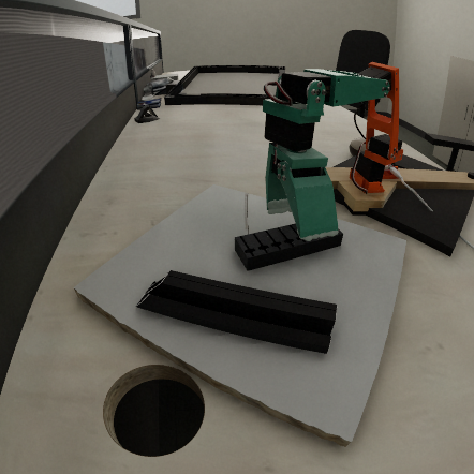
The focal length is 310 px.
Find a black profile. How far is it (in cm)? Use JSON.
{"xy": [236, 317], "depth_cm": 24.5}
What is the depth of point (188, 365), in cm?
22.9
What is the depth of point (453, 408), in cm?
18.4
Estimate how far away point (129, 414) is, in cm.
57.7
